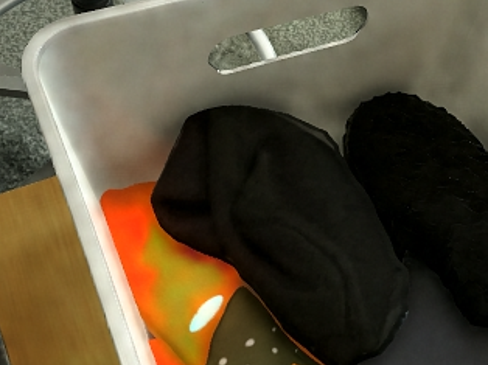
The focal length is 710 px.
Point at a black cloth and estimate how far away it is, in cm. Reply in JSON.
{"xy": [330, 297], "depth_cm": 37.4}
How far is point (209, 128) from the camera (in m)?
0.429
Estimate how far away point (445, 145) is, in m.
0.482
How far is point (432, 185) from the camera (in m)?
0.454
